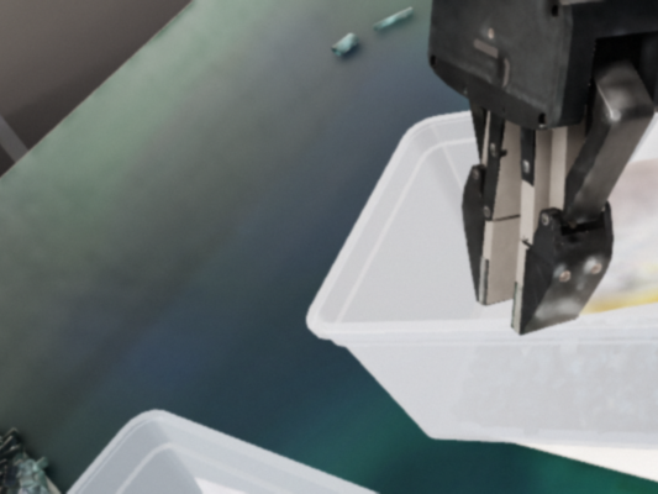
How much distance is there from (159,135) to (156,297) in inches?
11.98

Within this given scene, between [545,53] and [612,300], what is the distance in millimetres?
305

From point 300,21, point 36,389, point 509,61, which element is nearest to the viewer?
point 509,61

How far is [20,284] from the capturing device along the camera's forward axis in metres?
1.013

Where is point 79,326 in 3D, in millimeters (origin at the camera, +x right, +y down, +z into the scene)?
(-218, 70, 897)

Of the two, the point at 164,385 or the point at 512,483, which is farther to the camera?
the point at 164,385

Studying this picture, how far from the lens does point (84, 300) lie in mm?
927

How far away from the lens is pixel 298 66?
3.577 feet

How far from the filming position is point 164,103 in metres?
1.188

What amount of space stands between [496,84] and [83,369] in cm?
58.0

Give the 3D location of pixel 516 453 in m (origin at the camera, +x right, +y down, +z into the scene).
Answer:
(0.104, 0.115, 0.565)

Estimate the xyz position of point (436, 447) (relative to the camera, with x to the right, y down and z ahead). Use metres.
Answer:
(0.063, 0.117, 0.596)

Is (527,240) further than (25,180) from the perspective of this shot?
No

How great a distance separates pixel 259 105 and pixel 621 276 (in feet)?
1.857

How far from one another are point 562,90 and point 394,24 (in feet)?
2.499

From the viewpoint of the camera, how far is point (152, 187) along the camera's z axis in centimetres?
103.7

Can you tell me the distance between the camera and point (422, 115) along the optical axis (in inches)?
35.01

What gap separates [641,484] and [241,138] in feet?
2.003

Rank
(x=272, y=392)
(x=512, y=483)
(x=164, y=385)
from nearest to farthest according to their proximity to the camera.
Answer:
1. (x=512, y=483)
2. (x=272, y=392)
3. (x=164, y=385)

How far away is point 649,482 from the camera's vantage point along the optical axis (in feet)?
1.679

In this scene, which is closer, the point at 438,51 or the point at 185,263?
the point at 438,51

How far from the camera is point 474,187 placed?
1.303 feet

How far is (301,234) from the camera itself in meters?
0.839
